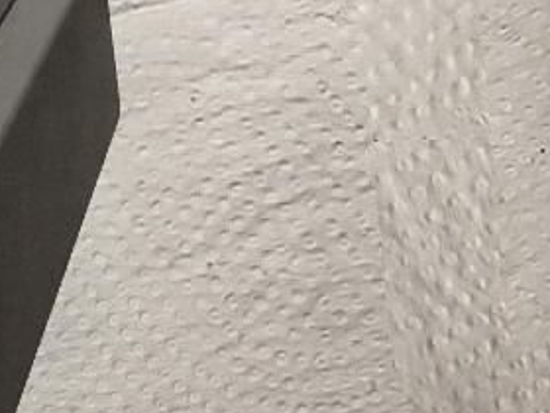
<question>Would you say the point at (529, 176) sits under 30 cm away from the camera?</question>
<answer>yes</answer>
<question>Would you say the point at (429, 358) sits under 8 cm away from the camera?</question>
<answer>no</answer>
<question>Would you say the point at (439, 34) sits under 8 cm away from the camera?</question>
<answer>no</answer>
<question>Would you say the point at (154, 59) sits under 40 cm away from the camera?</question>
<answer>yes</answer>
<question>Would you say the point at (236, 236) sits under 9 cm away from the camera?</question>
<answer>no</answer>
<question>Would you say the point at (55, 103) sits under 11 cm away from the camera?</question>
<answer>yes</answer>
